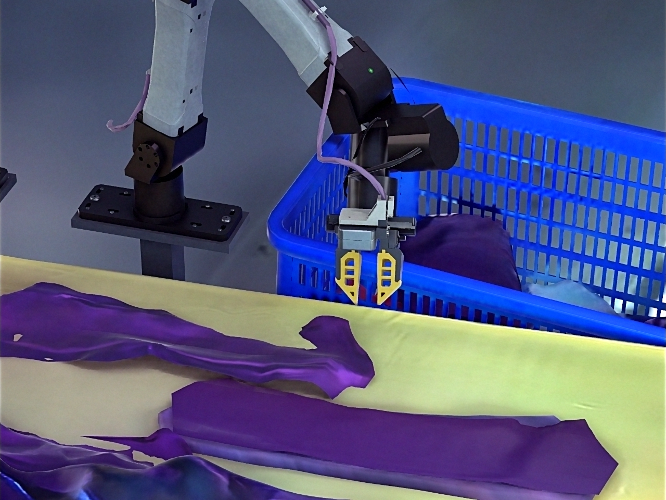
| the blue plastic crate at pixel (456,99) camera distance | 2.93 m |
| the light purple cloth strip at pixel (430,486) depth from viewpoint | 2.26 m |
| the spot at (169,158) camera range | 2.57 m |
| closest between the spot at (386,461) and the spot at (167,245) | the spot at (386,461) |
